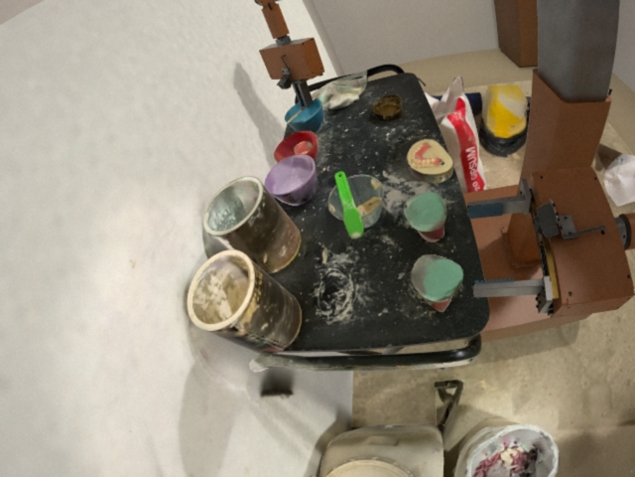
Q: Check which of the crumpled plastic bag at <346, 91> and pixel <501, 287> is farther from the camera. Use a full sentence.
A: As for the crumpled plastic bag at <346, 91> and pixel <501, 287>, the farther away is the crumpled plastic bag at <346, 91>.
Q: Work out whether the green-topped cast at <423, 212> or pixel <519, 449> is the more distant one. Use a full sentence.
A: As for the green-topped cast at <423, 212> and pixel <519, 449>, the farther away is pixel <519, 449>.
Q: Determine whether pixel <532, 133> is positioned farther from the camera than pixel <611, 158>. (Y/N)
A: N
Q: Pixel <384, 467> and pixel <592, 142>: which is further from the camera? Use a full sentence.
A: Of pixel <384, 467> and pixel <592, 142>, the more distant from the viewpoint is pixel <384, 467>.
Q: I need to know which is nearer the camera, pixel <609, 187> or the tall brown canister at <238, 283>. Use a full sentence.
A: Checking pixel <609, 187> against the tall brown canister at <238, 283>, the one with less depth is the tall brown canister at <238, 283>.
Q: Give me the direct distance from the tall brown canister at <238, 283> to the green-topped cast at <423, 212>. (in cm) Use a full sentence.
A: The segment joining the tall brown canister at <238, 283> and the green-topped cast at <423, 212> has a length of 31.6 cm.
